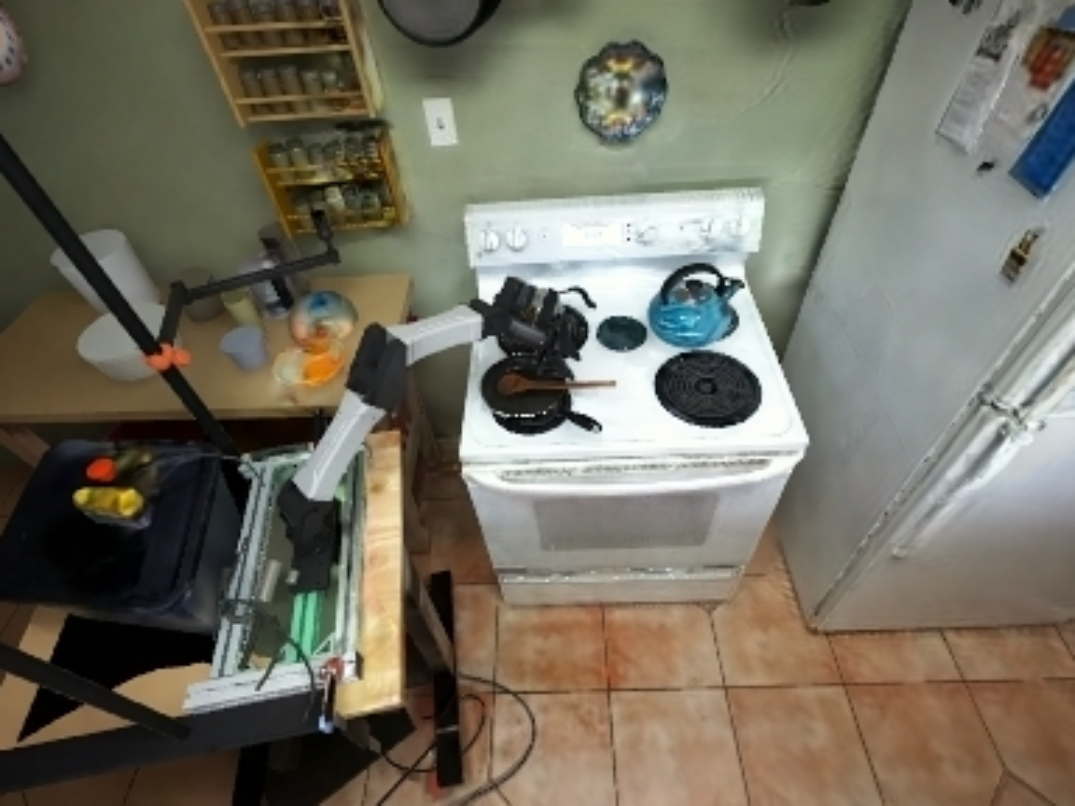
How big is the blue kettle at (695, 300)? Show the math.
Real size ≈ 20.8 cm
Edge pixels: (672, 346), (713, 266)
Size in the image = √((713 − 672)² + (346 − 266)²) = 90 px
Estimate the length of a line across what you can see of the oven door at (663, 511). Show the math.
Real size ≈ 74.7 cm
Edge pixels: (479, 519), (774, 507)
Size in the image = √((774 − 479)² + (519 − 507)²) = 295 px
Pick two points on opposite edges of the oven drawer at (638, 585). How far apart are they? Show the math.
Real size ≈ 74.6 cm
Edge pixels: (501, 588), (738, 583)
Size in the image = √((738 − 501)² + (588 − 583)²) = 237 px
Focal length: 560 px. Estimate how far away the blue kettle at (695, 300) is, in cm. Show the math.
Depth = focal length × real size / size in the image = 560 × 20.8 / 90 = 129.4 cm
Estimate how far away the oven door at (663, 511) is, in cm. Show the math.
Depth = focal length × real size / size in the image = 560 × 74.7 / 295 = 141.8 cm
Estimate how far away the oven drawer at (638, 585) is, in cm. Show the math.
Depth = focal length × real size / size in the image = 560 × 74.6 / 237 = 176.3 cm
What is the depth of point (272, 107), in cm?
128.5
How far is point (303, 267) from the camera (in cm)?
139.2
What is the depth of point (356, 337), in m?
1.513
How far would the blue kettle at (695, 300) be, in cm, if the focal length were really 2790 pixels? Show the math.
Depth = focal length × real size / size in the image = 2790 × 20.8 / 90 = 644.8 cm
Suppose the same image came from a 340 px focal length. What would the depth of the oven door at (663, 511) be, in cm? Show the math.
Depth = focal length × real size / size in the image = 340 × 74.7 / 295 = 86.1 cm
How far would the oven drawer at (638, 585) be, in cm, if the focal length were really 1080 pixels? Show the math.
Depth = focal length × real size / size in the image = 1080 × 74.6 / 237 = 339.9 cm
